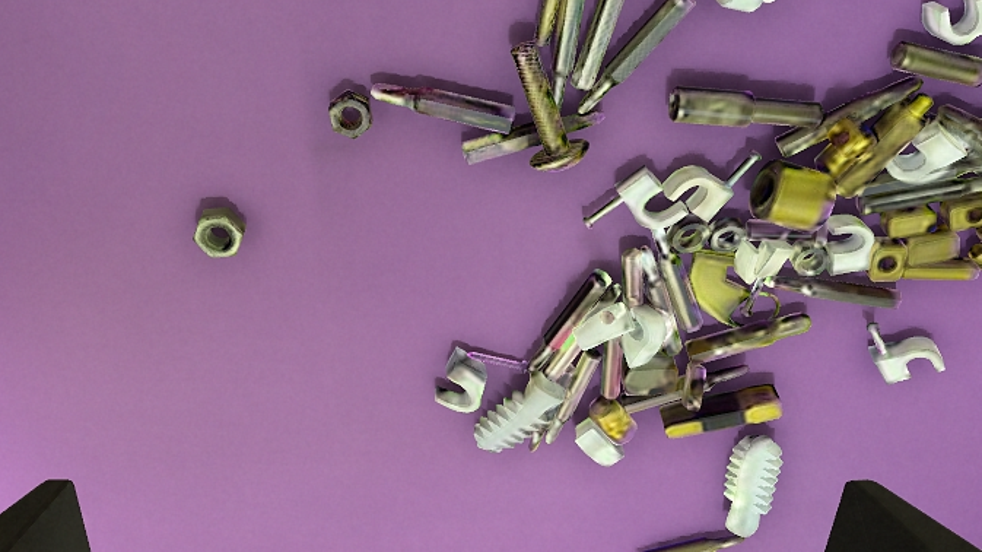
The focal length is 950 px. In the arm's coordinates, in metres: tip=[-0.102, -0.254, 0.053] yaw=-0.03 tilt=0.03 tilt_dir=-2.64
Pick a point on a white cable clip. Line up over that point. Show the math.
White cable clip: at (706, 196)
Going straight down, the gripper lands at: (453, 144)
Offset right in the picture: about 0.053 m
Offset up in the picture: about -0.008 m
Picture right, in the arm's axes = (cos(yaw), sin(yaw)) = (cos(-0.03), sin(-0.03)) = (1.000, -0.030)
Picture up, in the arm's axes = (-sin(yaw), cos(yaw)) = (0.030, 1.000)
Move = offset right * picture right + offset up * picture up = 0.053 * (1.000, -0.030) + (-0.008) * (0.030, 1.000) = (0.053, -0.010) m
Target = tip + move = (-0.102, -0.254) + (0.053, -0.010) = (-0.049, -0.264) m
Length of the move = sqrt(0.053^2 + (-0.010)^2) = 0.054 m
Already lined up (within 0.02 m)? 0.054 >= 0.02, so no
